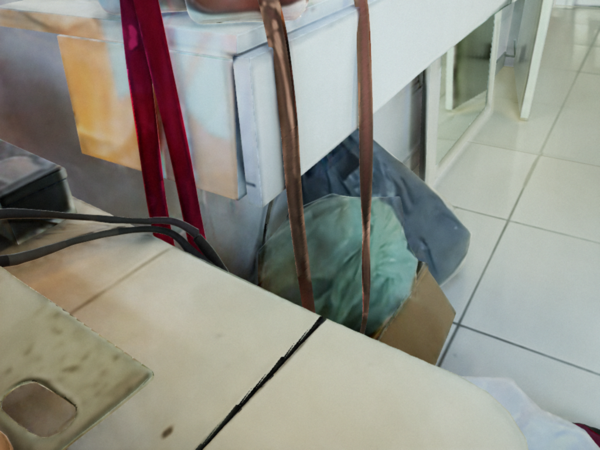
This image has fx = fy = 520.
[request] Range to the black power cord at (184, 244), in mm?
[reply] 370mm
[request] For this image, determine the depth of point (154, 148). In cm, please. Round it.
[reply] 44cm
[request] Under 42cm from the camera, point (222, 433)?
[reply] Yes
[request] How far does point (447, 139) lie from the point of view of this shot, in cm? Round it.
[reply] 173cm
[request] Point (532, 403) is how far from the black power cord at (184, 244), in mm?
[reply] 482mm
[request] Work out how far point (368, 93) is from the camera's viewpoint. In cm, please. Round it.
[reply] 51cm
